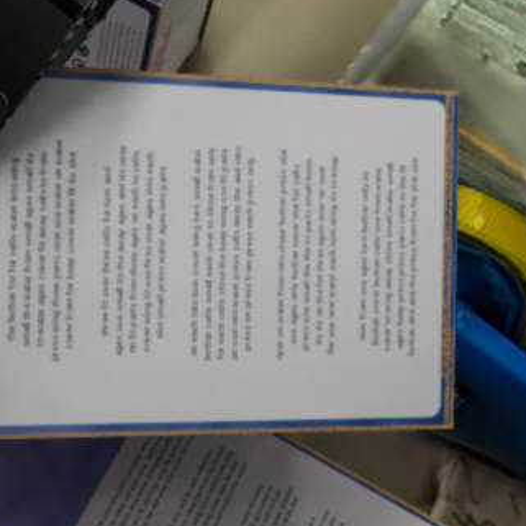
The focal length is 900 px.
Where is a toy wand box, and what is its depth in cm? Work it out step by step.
Position in the image: (297, 299)
Edges: (39, 78), (39, 438)
Span in the image = 438 - 78 = 360 px
Actual span ≈ 8.2 cm
Depth = focal length * actual span / span in the image = 900 * 8.2 / 360 = 20.5 cm
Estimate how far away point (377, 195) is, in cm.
22.2
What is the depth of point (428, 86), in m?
0.468
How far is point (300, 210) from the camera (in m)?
0.218
